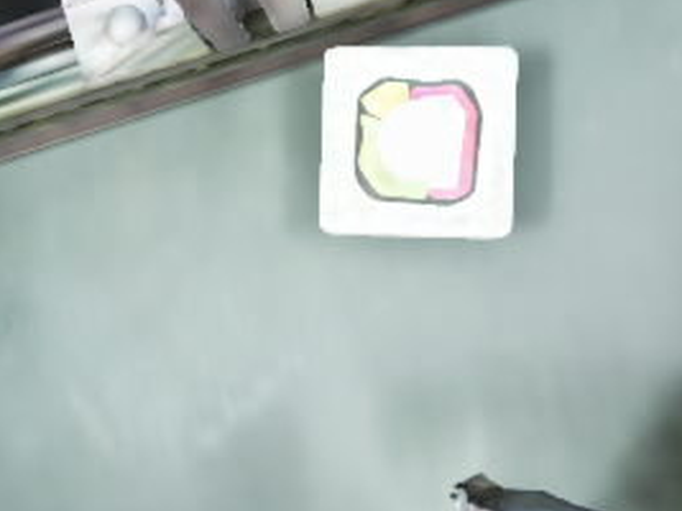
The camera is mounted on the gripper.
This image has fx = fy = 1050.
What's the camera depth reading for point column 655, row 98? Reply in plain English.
Close to 22.7 cm.
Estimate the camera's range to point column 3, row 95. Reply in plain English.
It's 21.6 cm away.
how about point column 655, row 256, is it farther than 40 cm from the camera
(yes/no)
No.
